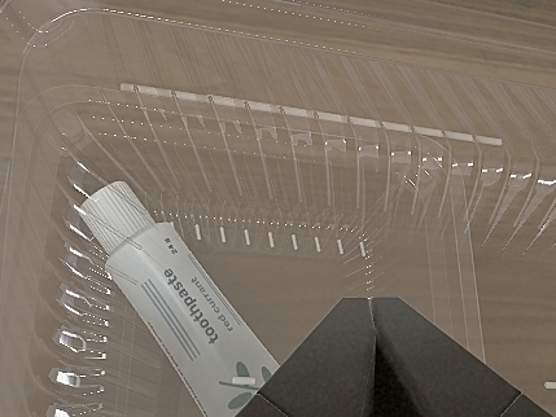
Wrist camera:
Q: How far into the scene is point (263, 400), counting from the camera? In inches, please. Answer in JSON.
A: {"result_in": 2.9}
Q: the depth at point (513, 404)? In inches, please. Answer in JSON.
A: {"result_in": 2.8}
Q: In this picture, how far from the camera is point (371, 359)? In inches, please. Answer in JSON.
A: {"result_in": 3.3}
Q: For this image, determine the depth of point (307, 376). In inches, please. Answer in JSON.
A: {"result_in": 3.1}
